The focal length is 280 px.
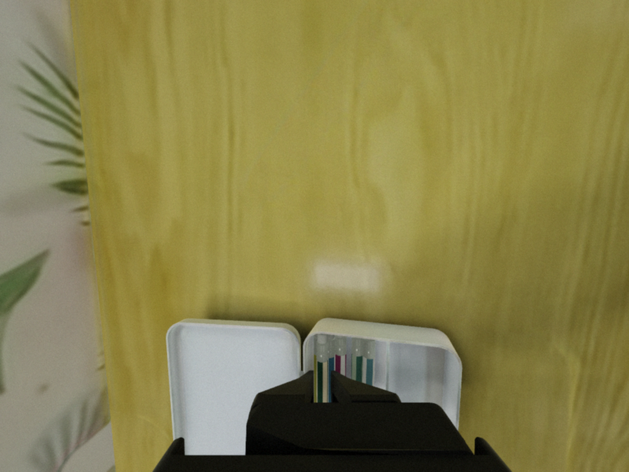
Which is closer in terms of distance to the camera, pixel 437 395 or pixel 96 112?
pixel 437 395

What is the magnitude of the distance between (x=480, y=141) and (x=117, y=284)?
28.7 cm

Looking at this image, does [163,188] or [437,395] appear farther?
[163,188]

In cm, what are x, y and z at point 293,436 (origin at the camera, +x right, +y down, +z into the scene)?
(-0.7, 6.5, 9.0)

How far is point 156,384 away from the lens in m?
0.237

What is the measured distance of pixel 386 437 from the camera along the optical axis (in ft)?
0.287

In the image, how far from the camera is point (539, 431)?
16.5 cm

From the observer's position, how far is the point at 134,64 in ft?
0.675

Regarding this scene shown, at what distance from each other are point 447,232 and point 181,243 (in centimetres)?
18.7

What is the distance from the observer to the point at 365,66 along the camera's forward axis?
0.166m

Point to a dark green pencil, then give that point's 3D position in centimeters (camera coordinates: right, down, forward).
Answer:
(322, 365), at (0.5, 8.3, 17.9)

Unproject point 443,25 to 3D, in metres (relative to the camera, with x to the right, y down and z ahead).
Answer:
(0.071, -0.116, 0.153)

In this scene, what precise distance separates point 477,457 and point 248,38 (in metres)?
0.235

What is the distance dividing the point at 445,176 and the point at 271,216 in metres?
0.112

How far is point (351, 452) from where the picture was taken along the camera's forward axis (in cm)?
8.5

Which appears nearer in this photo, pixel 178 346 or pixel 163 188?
pixel 178 346

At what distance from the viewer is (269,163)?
18.8 cm

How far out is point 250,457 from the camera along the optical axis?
79 millimetres
